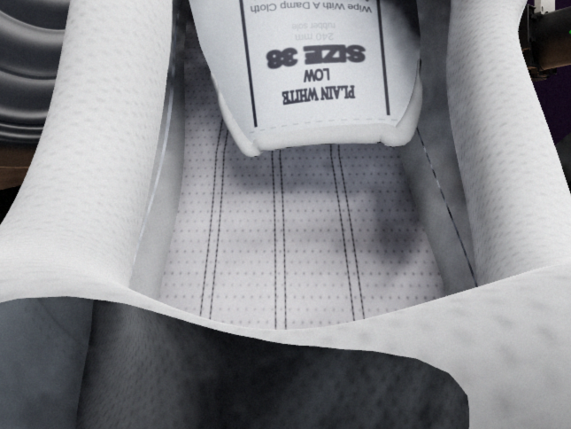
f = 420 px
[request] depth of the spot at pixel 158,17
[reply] Maybe 6.3 cm.
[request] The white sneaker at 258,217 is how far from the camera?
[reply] Close to 11.6 cm.
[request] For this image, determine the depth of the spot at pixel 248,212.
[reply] Somewhere near 11.7 cm.
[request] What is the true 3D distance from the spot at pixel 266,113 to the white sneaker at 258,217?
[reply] 3.1 cm
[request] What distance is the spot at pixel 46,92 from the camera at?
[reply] It's 20.0 cm away.
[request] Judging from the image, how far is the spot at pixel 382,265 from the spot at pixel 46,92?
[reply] Best guess: 17.8 cm.
